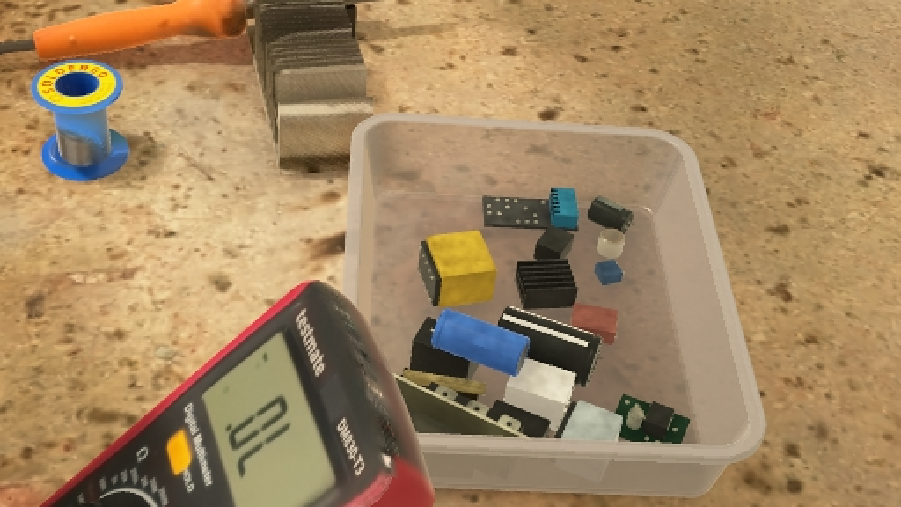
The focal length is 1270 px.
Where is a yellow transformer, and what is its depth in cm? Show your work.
Position in the image: (440, 261)
Opposite edges: (452, 233), (461, 304)
Size in pixels = sqrt((461 - 452)**2 + (304 - 233)**2) = 72 px
True size ~ 3.3 cm
Depth = focal length * true size / size in pixels = 1270 * 3.3 / 72 = 58.2 cm
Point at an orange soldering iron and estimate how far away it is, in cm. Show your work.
Position in the image: (233, 13)
Opposite edges: (142, 7), (146, 43)
Size in pixels = sqrt((146 - 142)**2 + (43 - 7)**2) = 36 px
True size ~ 1.9 cm
Depth = focal length * true size / size in pixels = 1270 * 1.9 / 36 = 67.0 cm
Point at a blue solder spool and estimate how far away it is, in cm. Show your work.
Position in the image: (81, 101)
Opposite edges: (74, 60), (86, 180)
Size in pixels = sqrt((86 - 74)**2 + (180 - 60)**2) = 121 px
True size ~ 5.9 cm
Depth = focal length * true size / size in pixels = 1270 * 5.9 / 121 = 61.9 cm
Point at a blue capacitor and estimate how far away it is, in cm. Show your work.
Position in the image: (483, 347)
Opposite edges: (435, 325), (525, 358)
Size in pixels = sqrt((525 - 435)**2 + (358 - 325)**2) = 96 px
True size ~ 4.0 cm
Depth = focal length * true size / size in pixels = 1270 * 4.0 / 96 = 52.9 cm
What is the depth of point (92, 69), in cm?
61.3
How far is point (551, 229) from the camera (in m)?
0.602
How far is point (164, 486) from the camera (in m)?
0.398
